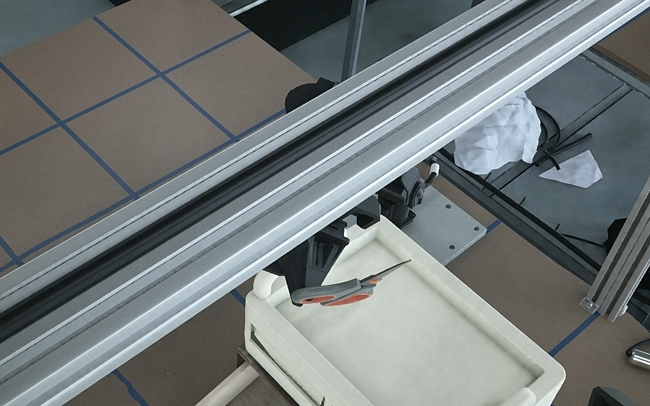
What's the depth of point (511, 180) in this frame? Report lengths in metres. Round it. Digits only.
2.7
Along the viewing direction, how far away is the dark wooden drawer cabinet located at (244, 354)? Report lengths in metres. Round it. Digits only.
1.2
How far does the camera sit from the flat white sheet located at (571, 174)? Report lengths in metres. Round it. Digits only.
2.7
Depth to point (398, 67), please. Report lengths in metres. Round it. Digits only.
0.6
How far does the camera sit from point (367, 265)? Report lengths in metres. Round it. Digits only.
1.2
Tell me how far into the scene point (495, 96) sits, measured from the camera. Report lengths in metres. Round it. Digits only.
0.6
